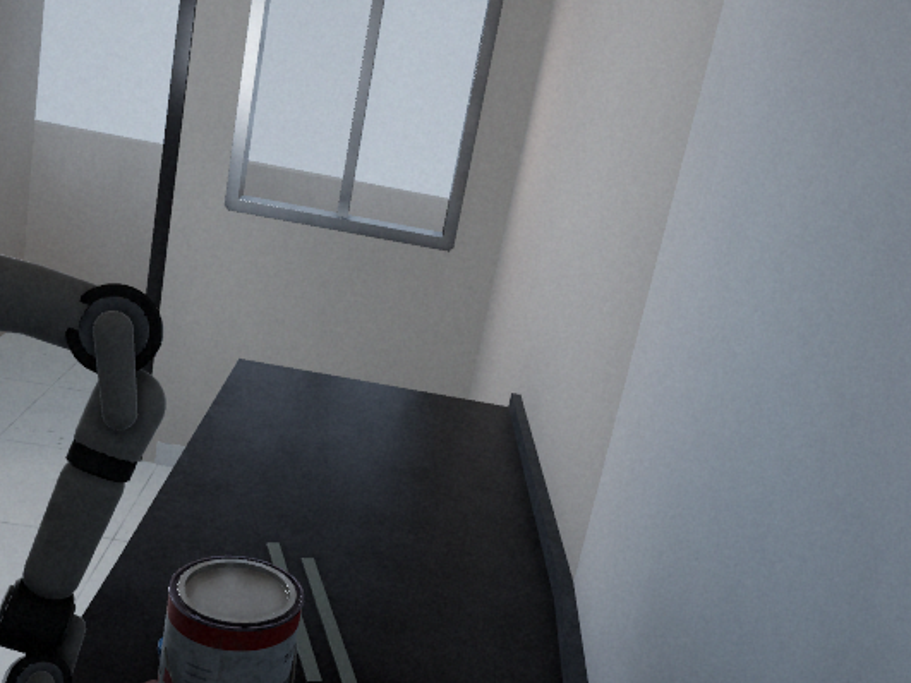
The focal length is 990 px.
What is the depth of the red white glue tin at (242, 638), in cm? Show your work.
Physical span ≈ 13.8 cm
Edge pixels: (165, 629), (294, 644)
Span in the image = √((294 − 165)² + (644 − 629)²) = 130 px
Distance = focal length × physical span ÷ span in the image = 990 × 13.8 ÷ 130 = 105.1 cm
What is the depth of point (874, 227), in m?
0.712
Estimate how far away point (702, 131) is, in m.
1.335
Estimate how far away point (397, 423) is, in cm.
224.9
